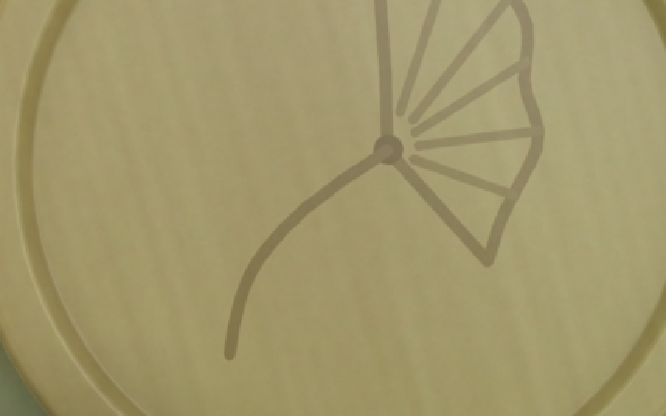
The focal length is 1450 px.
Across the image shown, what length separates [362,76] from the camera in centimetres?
13.8

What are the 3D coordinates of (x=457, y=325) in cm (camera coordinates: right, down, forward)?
(1.2, 1.1, 14.0)

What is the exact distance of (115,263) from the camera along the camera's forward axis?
0.140 meters

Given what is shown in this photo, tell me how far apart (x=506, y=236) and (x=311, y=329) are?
21mm

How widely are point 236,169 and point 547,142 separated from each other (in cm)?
3.0

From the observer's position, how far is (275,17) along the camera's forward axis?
13.8 centimetres

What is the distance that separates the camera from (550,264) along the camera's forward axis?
5.51 inches

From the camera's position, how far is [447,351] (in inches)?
5.53

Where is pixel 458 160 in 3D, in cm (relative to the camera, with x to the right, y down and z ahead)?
(1.2, -0.5, 13.9)

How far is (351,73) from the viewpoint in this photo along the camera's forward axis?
13.8 cm

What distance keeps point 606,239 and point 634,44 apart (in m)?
0.019

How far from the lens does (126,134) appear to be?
139mm

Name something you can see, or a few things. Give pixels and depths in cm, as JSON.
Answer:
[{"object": "tan wooden coaster", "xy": [295, 230], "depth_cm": 14.0}]

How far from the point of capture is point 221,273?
0.459ft
